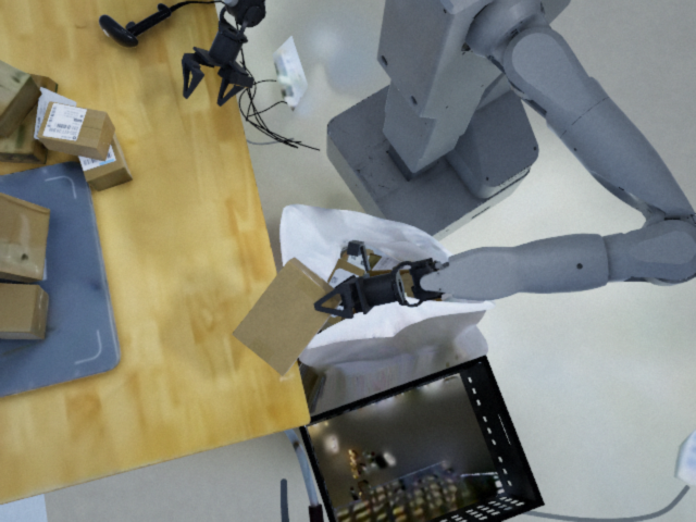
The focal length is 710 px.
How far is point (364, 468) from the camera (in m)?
1.898
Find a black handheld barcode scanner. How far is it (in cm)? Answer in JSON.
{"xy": [128, 41], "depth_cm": 171.6}
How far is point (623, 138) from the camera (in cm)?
125.4
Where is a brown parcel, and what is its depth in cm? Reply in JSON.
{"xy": [276, 336], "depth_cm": 137.7}
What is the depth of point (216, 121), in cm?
172.9
